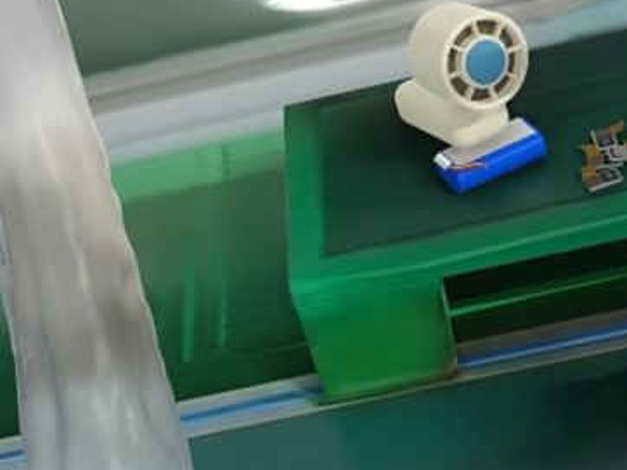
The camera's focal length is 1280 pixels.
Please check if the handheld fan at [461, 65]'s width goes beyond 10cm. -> no
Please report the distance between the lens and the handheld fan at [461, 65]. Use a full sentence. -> The depth of the handheld fan at [461, 65] is 80.1cm.
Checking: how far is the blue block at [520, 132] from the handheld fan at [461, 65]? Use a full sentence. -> Between the blue block at [520, 132] and the handheld fan at [461, 65], the distance is 9.0cm.
